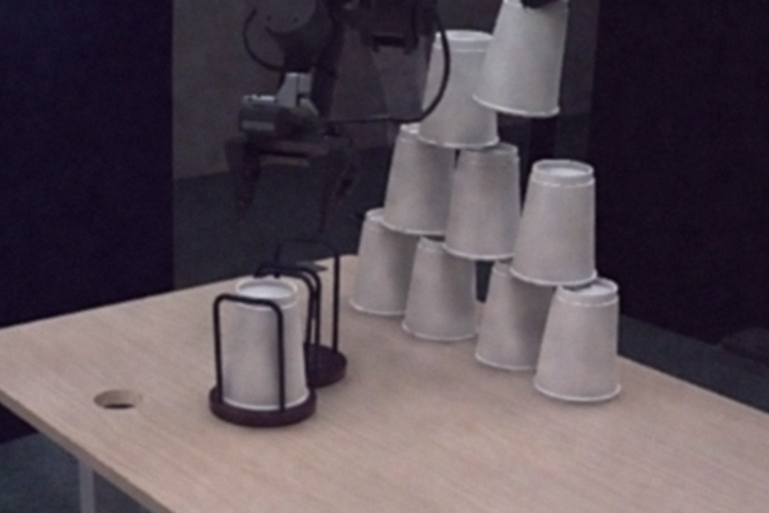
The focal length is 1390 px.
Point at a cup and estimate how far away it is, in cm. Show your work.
Position in the image: (526, 64)
Opposite edges: (512, 113), (538, 8)
Span in pixels = √((538 − 512)² + (113 − 8)²) = 108 px
Actual span ≈ 10.1 cm
Depth = focal length × actual span / span in pixels = 1390 × 10.1 / 108 = 130.0 cm
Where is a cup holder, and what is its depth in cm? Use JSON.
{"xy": [319, 363], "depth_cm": 141.8}
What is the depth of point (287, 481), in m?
1.232
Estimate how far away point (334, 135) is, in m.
1.327
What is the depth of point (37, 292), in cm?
271.0
